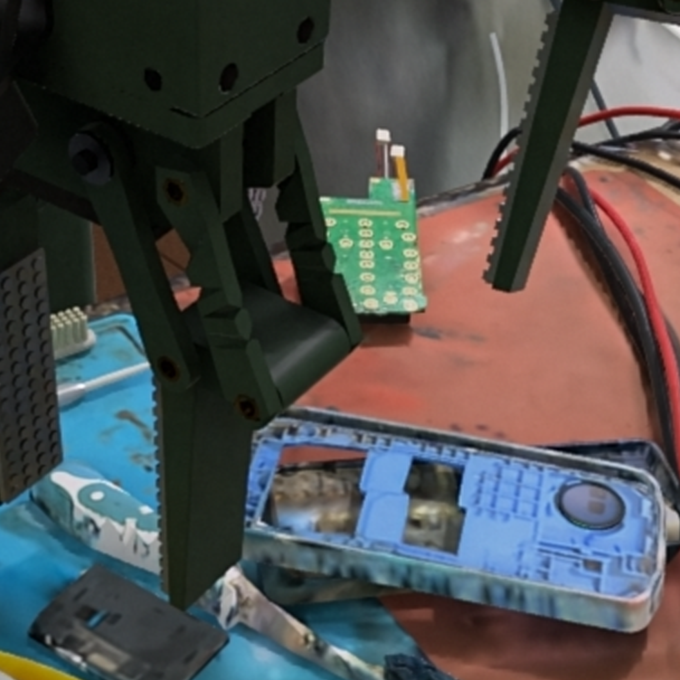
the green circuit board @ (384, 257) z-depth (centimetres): 56.0
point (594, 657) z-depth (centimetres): 42.8
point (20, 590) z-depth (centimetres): 43.5
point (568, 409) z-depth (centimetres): 51.4
